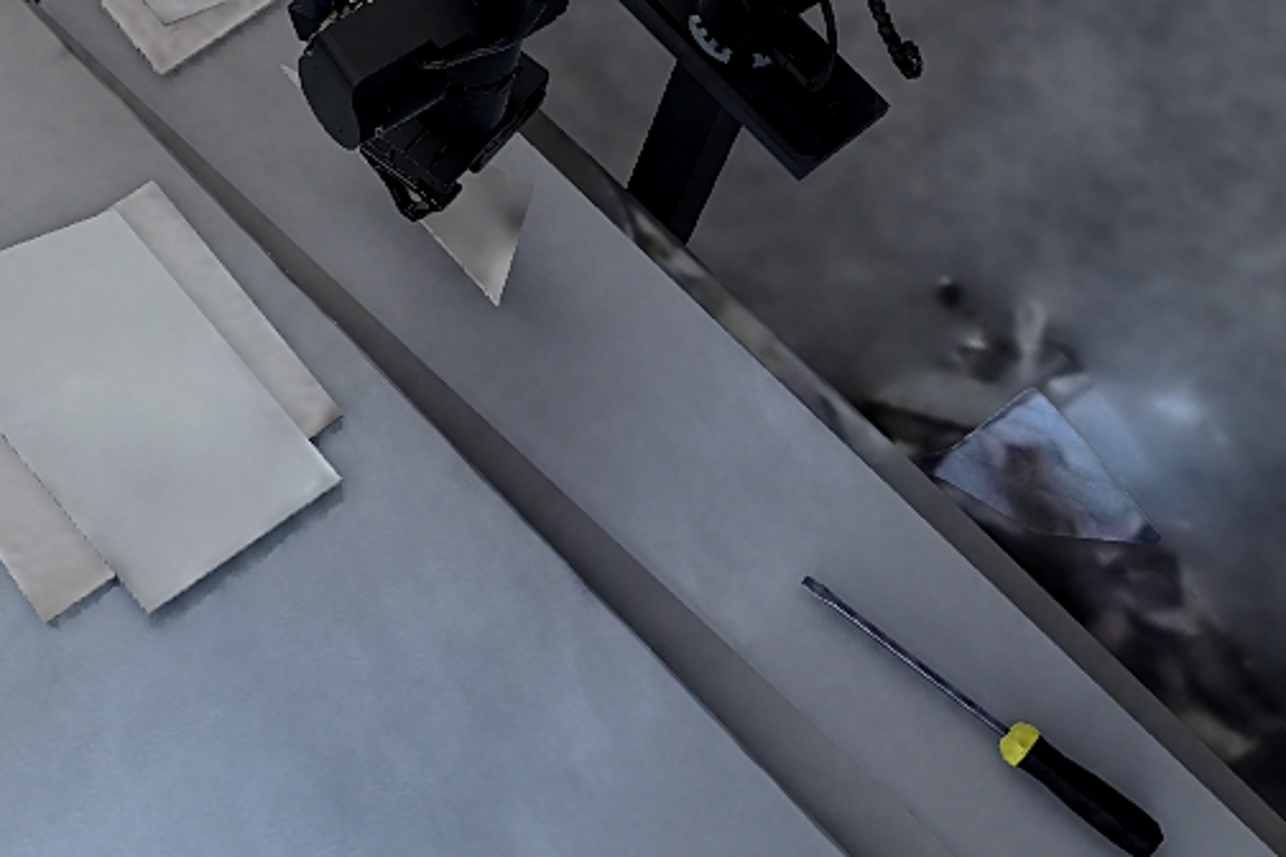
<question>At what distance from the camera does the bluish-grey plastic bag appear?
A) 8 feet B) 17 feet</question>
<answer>A</answer>
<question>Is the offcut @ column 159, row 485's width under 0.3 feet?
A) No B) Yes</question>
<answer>A</answer>
